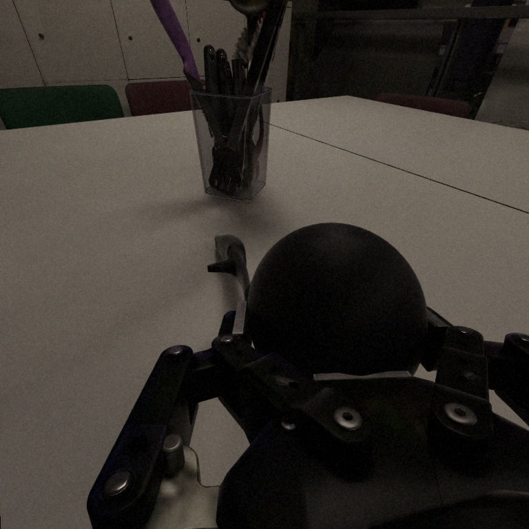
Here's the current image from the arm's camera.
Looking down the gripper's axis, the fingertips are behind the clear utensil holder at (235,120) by 32 cm.
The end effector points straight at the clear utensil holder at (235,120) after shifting 7 cm to the left and 15 cm up.
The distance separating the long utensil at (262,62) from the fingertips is 37 cm.
